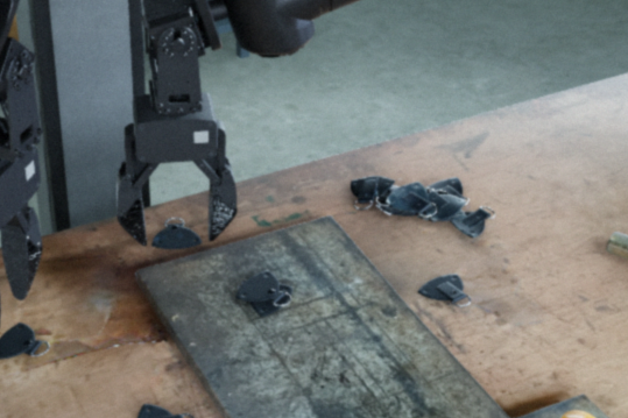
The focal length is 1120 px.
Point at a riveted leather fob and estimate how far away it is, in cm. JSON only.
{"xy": [170, 233], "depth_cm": 119.7}
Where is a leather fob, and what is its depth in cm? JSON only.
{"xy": [360, 189], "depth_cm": 127.5}
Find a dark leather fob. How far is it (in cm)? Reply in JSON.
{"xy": [468, 228], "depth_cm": 122.3}
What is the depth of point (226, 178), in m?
1.133
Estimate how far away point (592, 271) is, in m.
1.174
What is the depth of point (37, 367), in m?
1.029
